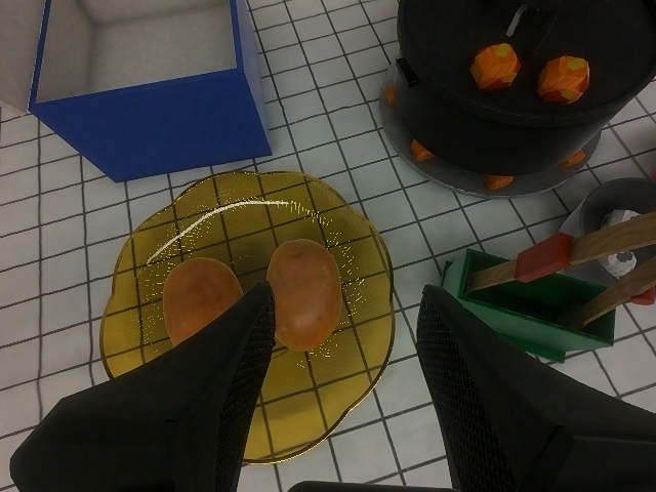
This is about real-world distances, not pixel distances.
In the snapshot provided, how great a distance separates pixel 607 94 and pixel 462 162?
0.115 meters

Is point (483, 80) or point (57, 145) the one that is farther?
point (57, 145)

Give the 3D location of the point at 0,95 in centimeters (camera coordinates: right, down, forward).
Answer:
(-24.8, -11.4, 26.4)

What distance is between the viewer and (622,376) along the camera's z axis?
292 millimetres

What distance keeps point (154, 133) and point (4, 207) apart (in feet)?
0.688

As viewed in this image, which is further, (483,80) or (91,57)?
(91,57)

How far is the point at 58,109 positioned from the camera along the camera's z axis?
0.929 feet

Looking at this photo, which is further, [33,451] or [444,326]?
[444,326]

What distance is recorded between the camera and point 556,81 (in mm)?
256

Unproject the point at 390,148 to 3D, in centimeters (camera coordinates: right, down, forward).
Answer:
(6.8, -10.8, 38.3)

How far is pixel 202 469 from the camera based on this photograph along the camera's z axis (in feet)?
0.198

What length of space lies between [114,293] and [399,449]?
27.3 cm

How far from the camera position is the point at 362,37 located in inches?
17.43

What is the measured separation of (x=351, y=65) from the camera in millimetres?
428

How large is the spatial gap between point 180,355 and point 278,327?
20.5 cm

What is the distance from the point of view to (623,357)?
0.974 feet

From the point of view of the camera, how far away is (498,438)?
0.210ft
